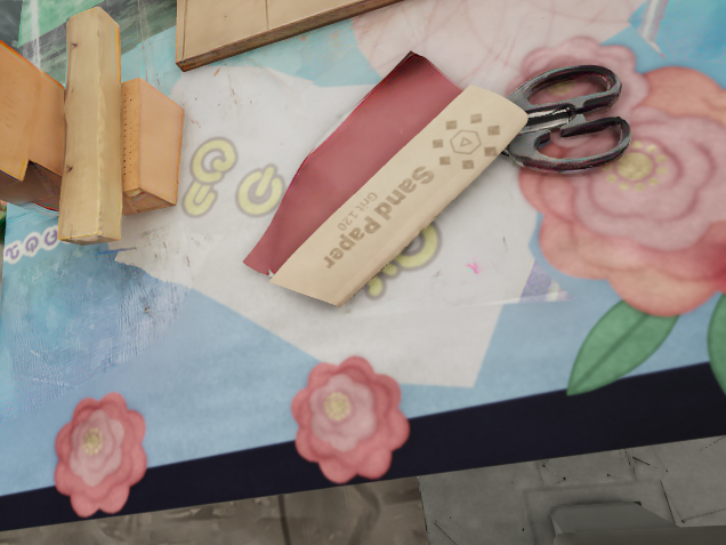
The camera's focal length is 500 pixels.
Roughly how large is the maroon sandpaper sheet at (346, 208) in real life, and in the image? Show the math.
Real size ≈ 20.7 cm
Edges: (272, 283), (471, 84)
Apparent size = √((471 − 272)² + (283 − 84)²) = 281 px
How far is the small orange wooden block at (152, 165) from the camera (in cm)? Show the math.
Real size ≈ 11.5 cm
Edges: (152, 85), (152, 210)
Apparent size = 210 − 85 = 125 px
Depth = focal length × real size / apparent size = 500 × 11.5 / 125 = 46.0 cm
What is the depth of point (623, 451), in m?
0.74
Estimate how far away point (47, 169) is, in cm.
42.3
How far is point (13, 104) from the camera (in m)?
0.40
